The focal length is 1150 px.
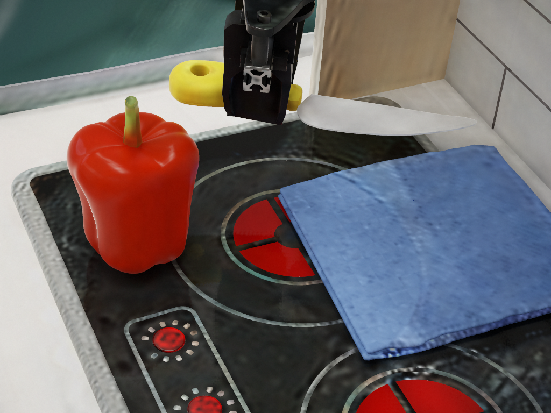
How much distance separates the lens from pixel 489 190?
50.9 cm

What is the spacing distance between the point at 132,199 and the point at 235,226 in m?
0.07

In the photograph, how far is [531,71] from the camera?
1.703 ft

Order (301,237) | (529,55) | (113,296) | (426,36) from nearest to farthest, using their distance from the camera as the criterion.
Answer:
1. (113,296)
2. (301,237)
3. (529,55)
4. (426,36)

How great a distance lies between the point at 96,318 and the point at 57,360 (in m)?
0.02

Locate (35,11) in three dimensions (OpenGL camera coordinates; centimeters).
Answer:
(-29.3, 23.9, -139.7)

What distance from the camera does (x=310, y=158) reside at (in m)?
0.53

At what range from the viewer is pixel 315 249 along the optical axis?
472 mm

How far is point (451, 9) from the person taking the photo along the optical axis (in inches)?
22.16

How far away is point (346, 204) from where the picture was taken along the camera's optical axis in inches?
19.50

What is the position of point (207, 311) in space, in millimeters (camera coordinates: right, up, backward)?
(-27, -41, -448)

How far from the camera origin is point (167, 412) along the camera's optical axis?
0.41 m

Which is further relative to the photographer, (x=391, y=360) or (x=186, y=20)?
(x=186, y=20)

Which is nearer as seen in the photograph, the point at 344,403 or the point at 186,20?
the point at 344,403

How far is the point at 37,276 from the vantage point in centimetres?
46.3

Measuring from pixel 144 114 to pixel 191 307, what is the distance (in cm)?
7.9

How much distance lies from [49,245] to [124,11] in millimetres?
975

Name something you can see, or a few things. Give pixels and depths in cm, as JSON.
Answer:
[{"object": "red capsicum", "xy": [140, 196], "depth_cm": 42.6}, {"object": "blue cloth", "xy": [424, 231], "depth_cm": 48.4}]
